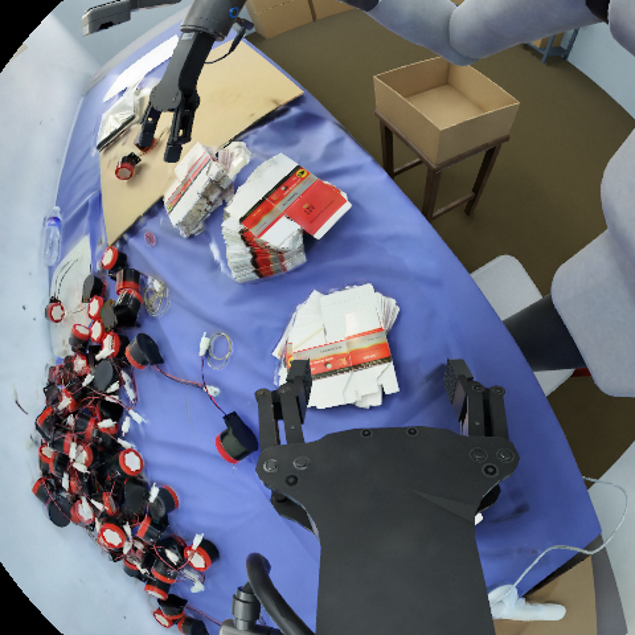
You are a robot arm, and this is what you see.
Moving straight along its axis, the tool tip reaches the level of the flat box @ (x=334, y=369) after 0.20m.
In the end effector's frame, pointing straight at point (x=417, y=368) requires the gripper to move down.
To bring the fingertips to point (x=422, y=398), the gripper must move 0.08m to the right, 0.18m down and 0.18m forward.
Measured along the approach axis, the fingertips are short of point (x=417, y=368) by 0.20m.
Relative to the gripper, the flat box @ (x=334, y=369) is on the left.
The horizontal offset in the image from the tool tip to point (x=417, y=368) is 0.07m to the right.
